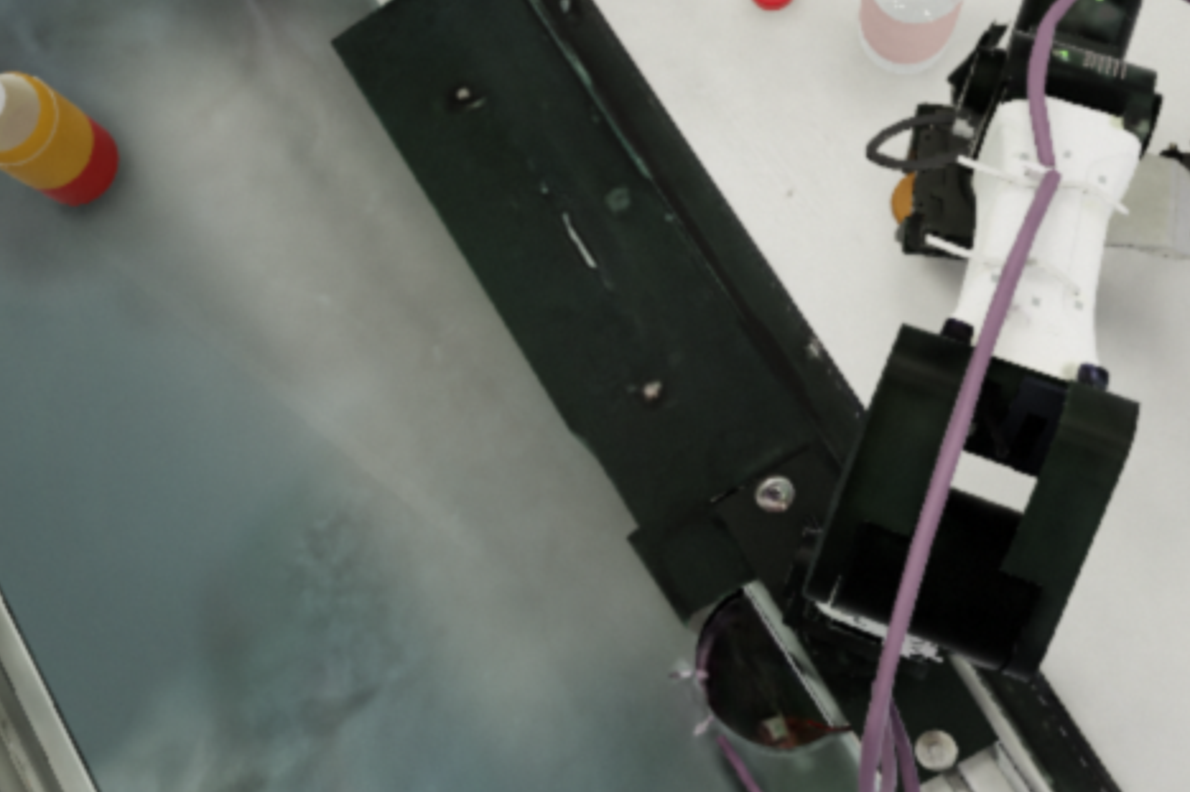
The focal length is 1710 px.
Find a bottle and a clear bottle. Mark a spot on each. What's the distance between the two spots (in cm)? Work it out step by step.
Bottle: pixel (26, 136), depth ≈ 108.2 cm
Clear bottle: pixel (903, 36), depth ≈ 103.6 cm
Gap in the image plane ≈ 54.5 cm
Depth gap = 108.2 - 103.6 = 4.6 cm
Total distance = sqrt(gap in the image plane^2 + depth gap^2) = sqrt(54.5^2 + 4.6^2) = 54.7 cm
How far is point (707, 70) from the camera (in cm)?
115.4
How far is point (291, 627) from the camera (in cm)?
111.9
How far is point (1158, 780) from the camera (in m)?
1.01
